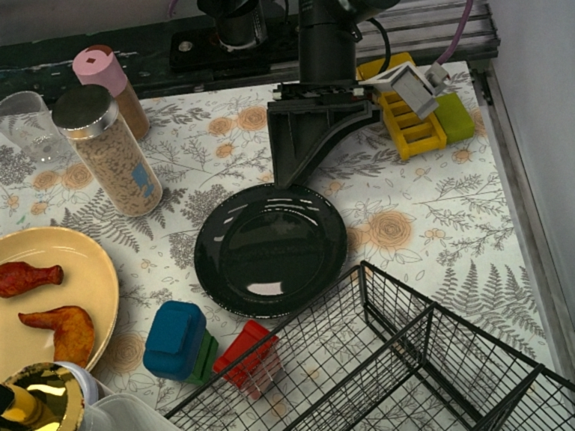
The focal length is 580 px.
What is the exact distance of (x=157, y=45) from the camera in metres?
0.790

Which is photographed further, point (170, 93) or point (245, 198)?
point (170, 93)

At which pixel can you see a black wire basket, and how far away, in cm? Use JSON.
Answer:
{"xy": [489, 423], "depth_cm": 32.6}

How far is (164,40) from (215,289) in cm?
40.8

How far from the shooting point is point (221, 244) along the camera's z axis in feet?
1.933

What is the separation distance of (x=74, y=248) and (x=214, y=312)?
0.566 ft

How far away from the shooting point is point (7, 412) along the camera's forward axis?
201 mm

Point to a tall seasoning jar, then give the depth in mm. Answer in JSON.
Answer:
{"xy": [121, 176], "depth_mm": 571}

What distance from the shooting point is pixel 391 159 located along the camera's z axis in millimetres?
624

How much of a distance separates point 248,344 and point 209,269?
0.119 meters

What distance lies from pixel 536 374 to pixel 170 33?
67.1 cm

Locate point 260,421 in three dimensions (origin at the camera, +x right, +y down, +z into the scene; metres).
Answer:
(-0.023, 0.177, 0.493)

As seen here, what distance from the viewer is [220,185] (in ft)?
2.098

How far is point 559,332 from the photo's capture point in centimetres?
54.7

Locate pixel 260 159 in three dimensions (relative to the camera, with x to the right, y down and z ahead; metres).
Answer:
(-0.030, -0.064, 0.651)

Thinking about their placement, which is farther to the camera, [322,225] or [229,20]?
[229,20]

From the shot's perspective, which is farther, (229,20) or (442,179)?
(229,20)

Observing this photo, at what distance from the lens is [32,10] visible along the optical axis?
0.885 m

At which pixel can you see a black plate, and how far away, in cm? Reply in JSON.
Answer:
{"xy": [290, 263], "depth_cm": 56.5}

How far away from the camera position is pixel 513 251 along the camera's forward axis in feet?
1.788
